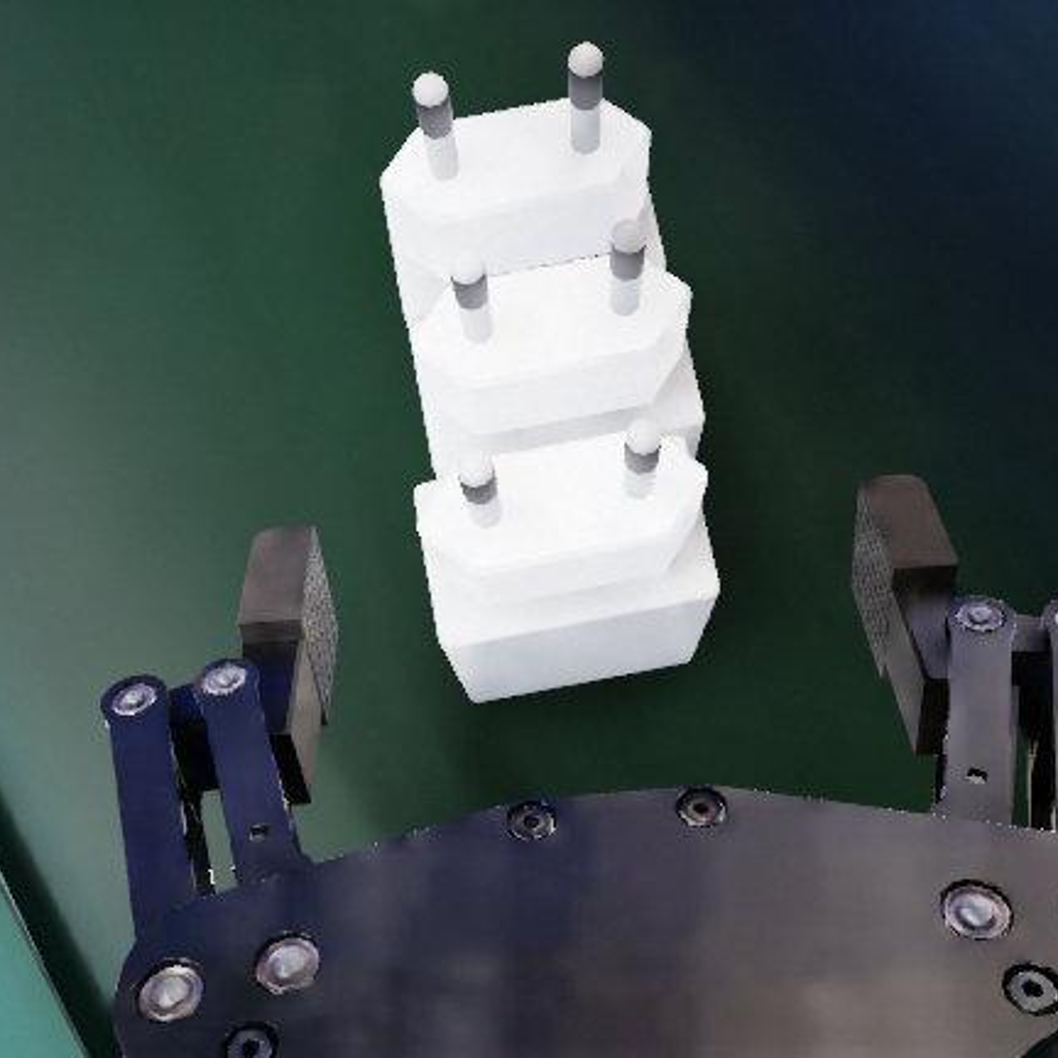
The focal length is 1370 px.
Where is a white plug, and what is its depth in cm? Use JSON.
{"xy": [503, 530], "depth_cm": 16.1}
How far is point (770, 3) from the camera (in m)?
0.256
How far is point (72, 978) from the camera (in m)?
0.214
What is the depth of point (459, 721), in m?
0.222
